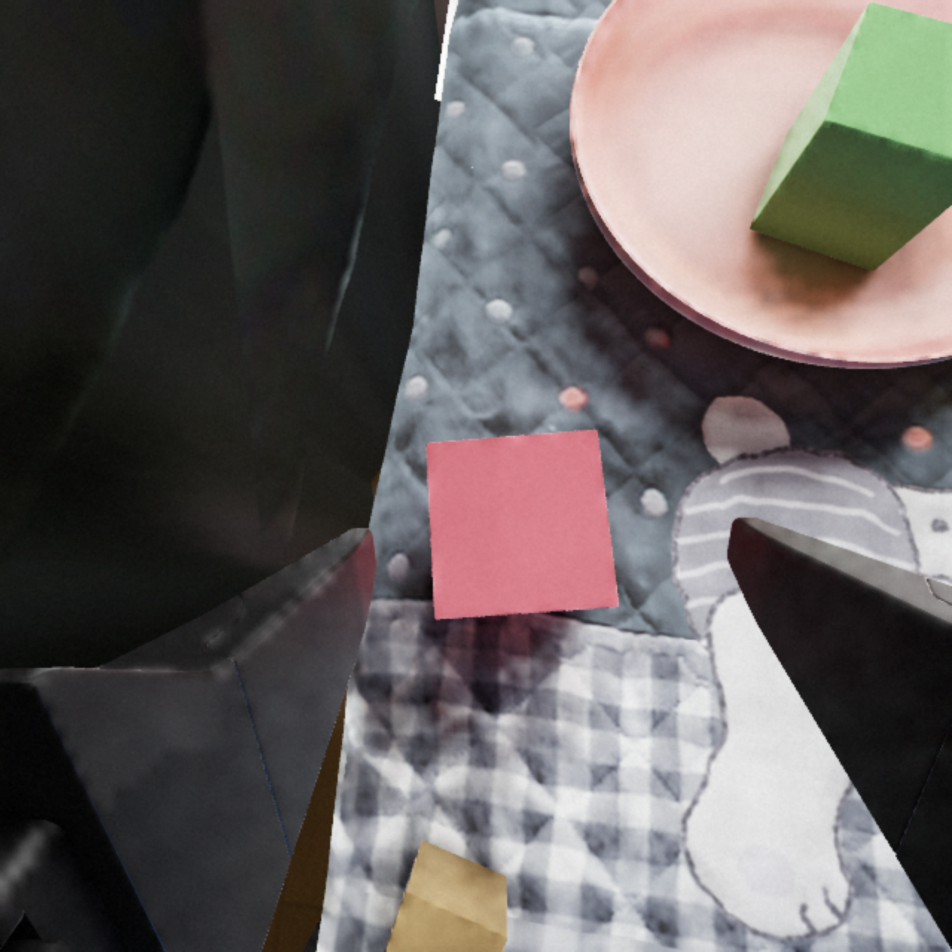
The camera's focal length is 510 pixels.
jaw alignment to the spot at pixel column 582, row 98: right: 23 mm; up: 117 mm
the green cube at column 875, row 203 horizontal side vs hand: right
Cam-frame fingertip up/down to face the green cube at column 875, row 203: up
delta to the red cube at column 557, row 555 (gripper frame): right: 6 mm; down: 17 mm; forward: 23 mm
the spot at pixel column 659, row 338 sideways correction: right: 55 mm
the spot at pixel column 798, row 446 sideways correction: right: 103 mm
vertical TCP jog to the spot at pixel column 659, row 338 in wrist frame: up: 29 mm
